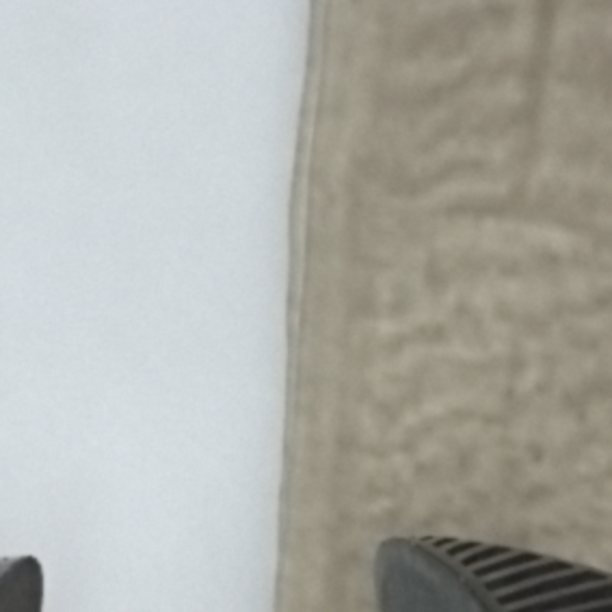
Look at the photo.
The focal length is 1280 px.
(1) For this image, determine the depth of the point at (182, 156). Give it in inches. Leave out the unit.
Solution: 8.0
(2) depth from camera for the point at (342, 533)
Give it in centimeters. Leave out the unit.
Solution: 20.1
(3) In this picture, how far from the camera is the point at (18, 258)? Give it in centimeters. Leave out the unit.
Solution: 22.1
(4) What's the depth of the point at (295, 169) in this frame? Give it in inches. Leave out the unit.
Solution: 7.5
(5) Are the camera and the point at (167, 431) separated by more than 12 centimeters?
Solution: Yes.
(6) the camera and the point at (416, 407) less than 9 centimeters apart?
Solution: No.
